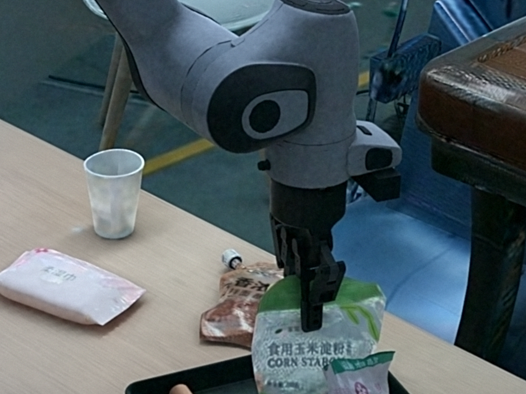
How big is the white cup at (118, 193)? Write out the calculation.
Actual size ≈ 11.1 cm
Endpoints: (111, 149), (126, 235)
Size in pixels = √((126 − 111)² + (235 − 149)²) = 87 px
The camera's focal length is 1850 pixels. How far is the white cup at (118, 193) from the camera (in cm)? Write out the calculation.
Distance = focal length × actual size / size in pixels = 1850 × 11.1 / 87 = 236.0 cm
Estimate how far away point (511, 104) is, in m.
2.61
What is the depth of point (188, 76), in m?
1.68
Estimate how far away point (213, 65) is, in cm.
166.7
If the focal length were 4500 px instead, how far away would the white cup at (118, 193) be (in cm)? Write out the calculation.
Distance = focal length × actual size / size in pixels = 4500 × 11.1 / 87 = 574.1 cm
